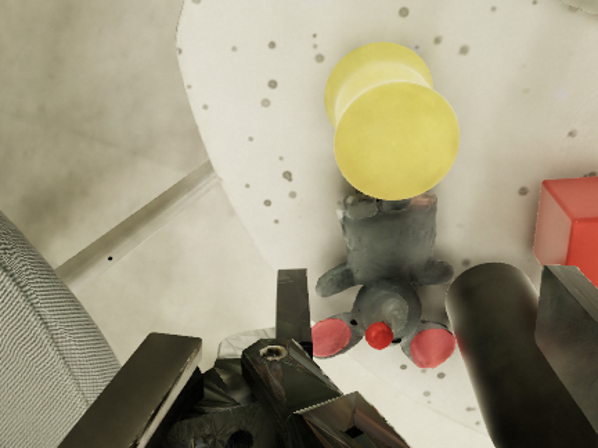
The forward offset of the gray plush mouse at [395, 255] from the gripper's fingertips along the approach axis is 5 centimetres.
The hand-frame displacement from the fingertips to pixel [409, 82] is 0 centimetres to the left, 5 centimetres up and 2 centimetres forward.
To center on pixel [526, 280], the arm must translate right.
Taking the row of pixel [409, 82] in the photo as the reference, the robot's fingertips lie below it.
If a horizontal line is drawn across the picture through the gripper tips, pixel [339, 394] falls below it.
